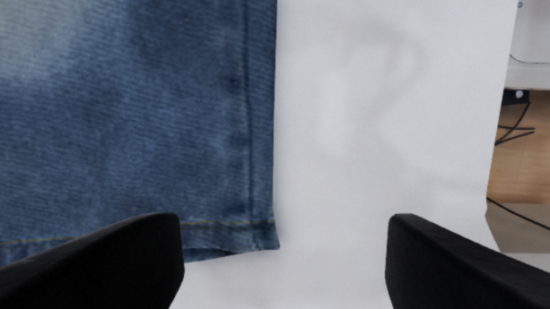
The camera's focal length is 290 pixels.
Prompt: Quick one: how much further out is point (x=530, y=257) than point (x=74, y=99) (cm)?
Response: 39 cm

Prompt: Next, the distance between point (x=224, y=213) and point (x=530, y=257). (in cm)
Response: 66 cm

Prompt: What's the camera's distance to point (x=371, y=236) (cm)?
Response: 14 cm

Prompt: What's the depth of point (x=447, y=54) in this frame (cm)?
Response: 12 cm

